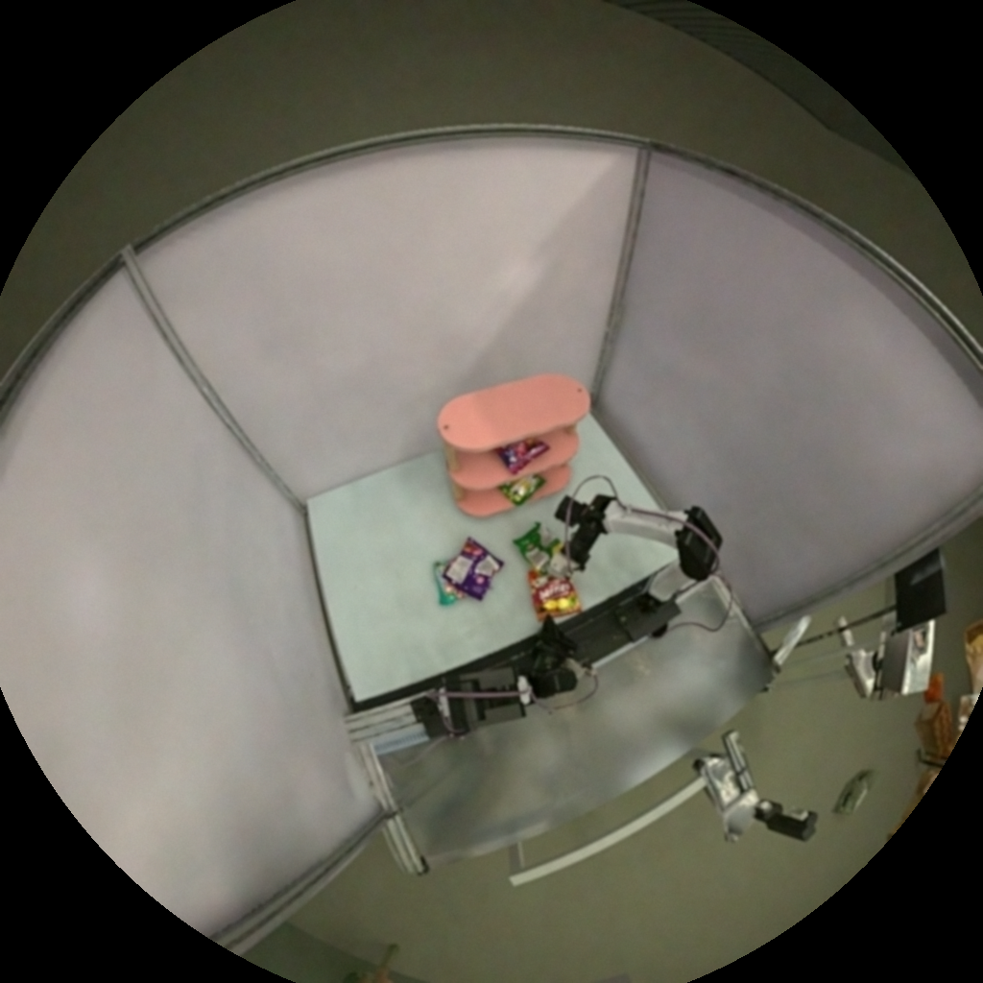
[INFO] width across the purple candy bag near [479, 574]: 12.0 cm
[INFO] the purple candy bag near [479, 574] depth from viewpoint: 99.5 cm
